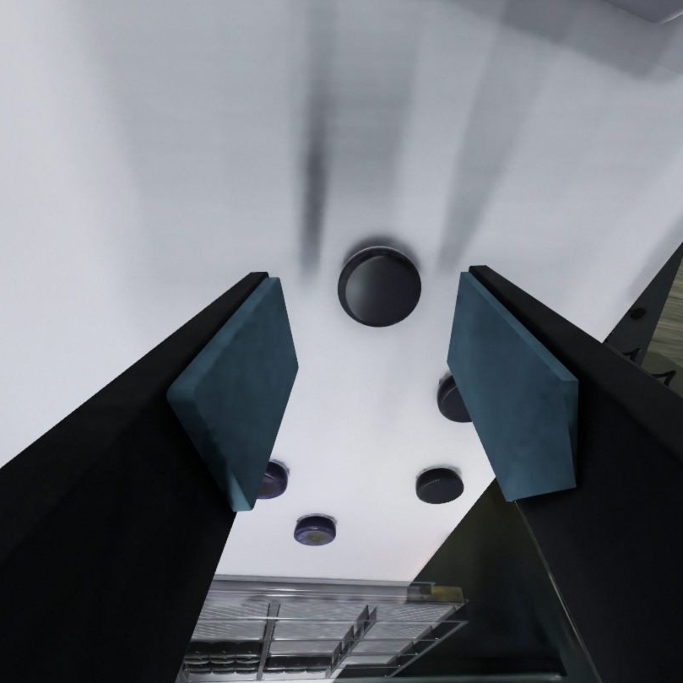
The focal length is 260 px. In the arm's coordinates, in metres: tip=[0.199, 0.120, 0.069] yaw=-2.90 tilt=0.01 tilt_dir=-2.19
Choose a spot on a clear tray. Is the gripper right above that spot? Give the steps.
Clear tray: pixel (418, 615)
Spot straight below the gripper: (368, 283)
Error right in the picture: about 0.040 m
Error up in the picture: about -0.360 m
Picture right, in the arm's axes = (cos(yaw), sin(yaw)) = (cos(-2.90), sin(-2.90)) = (-0.971, -0.239)
Picture up, in the arm's axes = (-sin(yaw), cos(yaw)) = (0.239, -0.971)
Move = error right * picture right + error up * picture up = 0.040 * (-0.971, -0.239) + (-0.360) * (0.239, -0.971) = (-0.125, 0.340) m
New position = tip + move = (0.199, 0.120) + (-0.125, 0.340) = (0.074, 0.460) m
Length of the move = sqrt((-0.125)^2 + 0.340^2) = 0.362 m
Lined up (within 0.02 m)? 0.362 >= 0.02, so no
